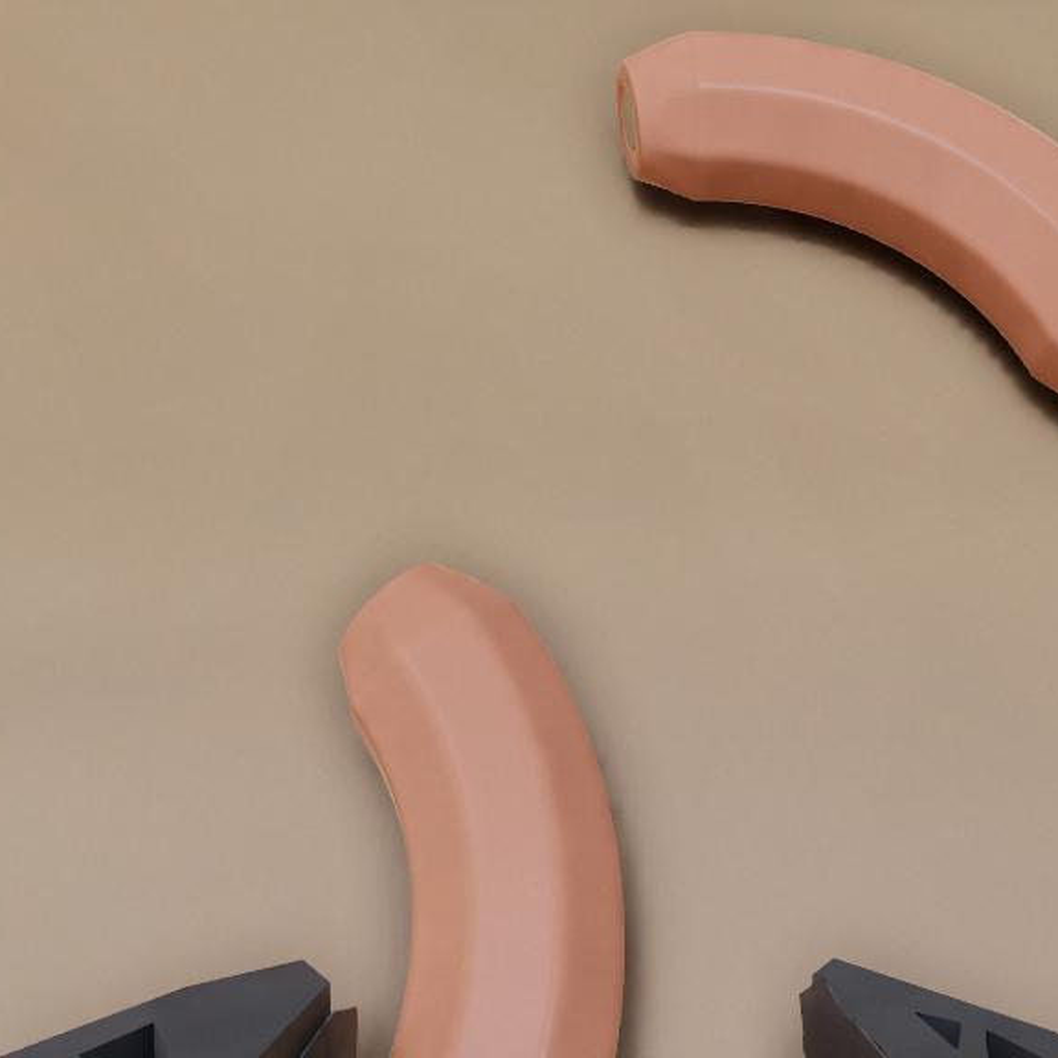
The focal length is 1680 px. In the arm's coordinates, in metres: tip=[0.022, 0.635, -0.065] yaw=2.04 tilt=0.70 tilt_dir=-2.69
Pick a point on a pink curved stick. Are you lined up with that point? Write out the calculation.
Pink curved stick: at (511, 983)
Where the gripper would land if lowered vertically: (574, 1044)
Error right in the image ≈ -0.004 m
Error up in the image ≈ 0.004 m
Image right, in the arm's axes = (cos(yaw), sin(yaw)) = (cos(2.04), sin(2.04)) = (-0.452, 0.892)
Image up, in the arm's axes = (-sin(yaw), cos(yaw)) = (-0.892, -0.452)
Move = error right · image right + error up · image up = -0.004 · (-0.452, 0.892) + 0.004 · (-0.892, -0.452) = (-0.002, -0.005) m
Target = tip + move = (0.022, 0.635) + (-0.002, -0.005) = (0.020, 0.630) m
Length of the move = √((-0.002)² + (-0.005)²) = 0.005 m
Lined up (within 0.02 m)? 0.005 < 0.02, so yes
